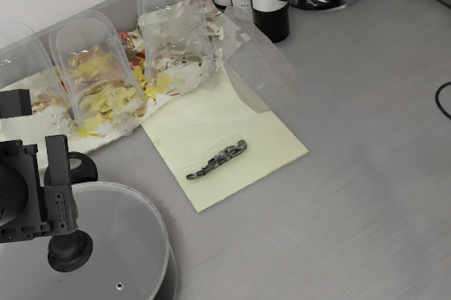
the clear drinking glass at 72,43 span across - 11.3 cm
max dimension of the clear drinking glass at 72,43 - 22.9 cm
